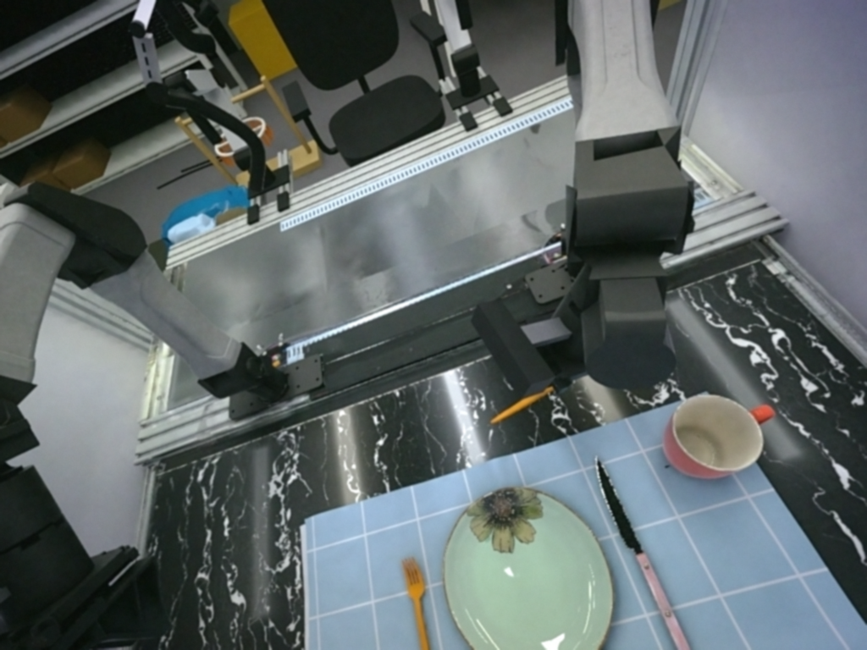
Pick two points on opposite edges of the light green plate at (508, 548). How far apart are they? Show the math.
Actual size ≈ 20.1 cm
Edge pixels: (443, 568), (609, 568)
Size in the image = 609 - 443 = 166 px
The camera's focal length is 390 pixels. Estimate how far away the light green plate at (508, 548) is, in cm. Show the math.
Depth = focal length · actual size / size in the image = 390 · 20.1 / 166 = 47.2 cm
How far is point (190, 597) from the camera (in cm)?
59.6
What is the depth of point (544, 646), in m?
0.44
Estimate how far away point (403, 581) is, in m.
0.52
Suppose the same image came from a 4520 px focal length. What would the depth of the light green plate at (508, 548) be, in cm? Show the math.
Depth = focal length · actual size / size in the image = 4520 · 20.1 / 166 = 547.3 cm
